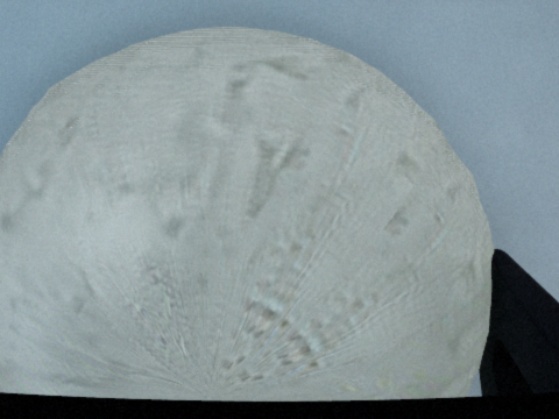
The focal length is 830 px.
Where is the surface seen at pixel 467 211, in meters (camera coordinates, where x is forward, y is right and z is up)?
(0.127, 0.029, 0.000)

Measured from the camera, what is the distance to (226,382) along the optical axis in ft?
0.370

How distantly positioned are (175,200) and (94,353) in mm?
25

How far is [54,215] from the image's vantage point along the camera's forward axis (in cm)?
11.6

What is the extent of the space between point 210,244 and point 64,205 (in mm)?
22

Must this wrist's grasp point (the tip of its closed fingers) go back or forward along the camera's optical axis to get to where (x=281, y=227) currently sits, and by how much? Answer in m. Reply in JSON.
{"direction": "back", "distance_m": 0.033}

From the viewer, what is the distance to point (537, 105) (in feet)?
0.502

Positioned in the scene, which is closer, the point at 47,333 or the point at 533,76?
the point at 47,333

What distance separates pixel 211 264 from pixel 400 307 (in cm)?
2.7

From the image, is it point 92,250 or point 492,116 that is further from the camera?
point 492,116

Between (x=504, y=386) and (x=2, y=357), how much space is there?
0.077 m

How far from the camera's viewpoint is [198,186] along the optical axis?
11.0 cm

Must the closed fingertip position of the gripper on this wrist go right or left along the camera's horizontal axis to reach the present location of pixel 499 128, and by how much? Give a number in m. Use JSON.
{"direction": "right", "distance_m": 0.049}

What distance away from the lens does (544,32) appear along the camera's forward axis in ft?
0.485

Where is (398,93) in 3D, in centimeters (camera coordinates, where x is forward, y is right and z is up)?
(12.9, 1.9, 1.8)

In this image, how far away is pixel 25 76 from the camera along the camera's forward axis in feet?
0.495

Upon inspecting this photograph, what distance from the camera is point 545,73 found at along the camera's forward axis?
151mm

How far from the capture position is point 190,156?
0.111 m

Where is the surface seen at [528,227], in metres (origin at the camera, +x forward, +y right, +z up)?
(0.162, 0.049, -0.004)

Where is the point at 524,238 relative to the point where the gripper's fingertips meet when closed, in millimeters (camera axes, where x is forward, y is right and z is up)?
(21, 56, 7)

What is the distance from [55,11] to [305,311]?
74 millimetres

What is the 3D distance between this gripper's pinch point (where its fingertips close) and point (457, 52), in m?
0.057

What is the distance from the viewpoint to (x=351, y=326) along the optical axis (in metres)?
0.113

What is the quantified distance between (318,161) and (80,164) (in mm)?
33
